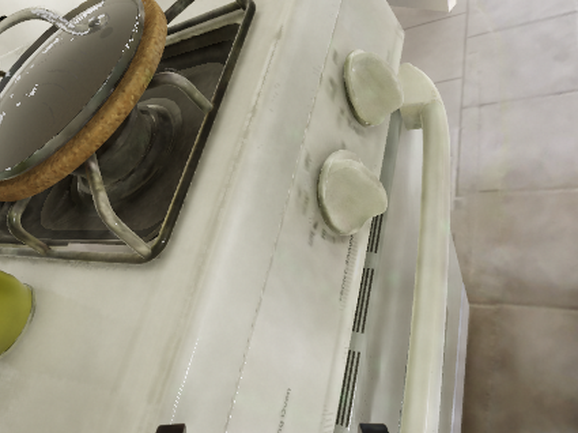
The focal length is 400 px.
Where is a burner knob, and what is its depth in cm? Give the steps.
Pixel: (336, 189)
Edge pixels: (319, 212), (372, 171)
Size in pixels = √((372 − 319)² + (212 − 171)²) = 67 px
Physical size ≈ 3.9 cm
Depth = focal length × physical size ÷ size in pixels = 400 × 3.9 ÷ 67 = 23.3 cm
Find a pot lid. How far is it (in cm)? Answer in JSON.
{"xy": [67, 63], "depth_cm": 26.2}
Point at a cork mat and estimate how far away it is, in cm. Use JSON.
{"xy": [124, 90], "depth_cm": 23.2}
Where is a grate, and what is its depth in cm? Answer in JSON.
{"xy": [203, 135], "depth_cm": 25.0}
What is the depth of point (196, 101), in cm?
25.1
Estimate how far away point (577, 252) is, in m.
0.92
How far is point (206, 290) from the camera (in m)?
0.18
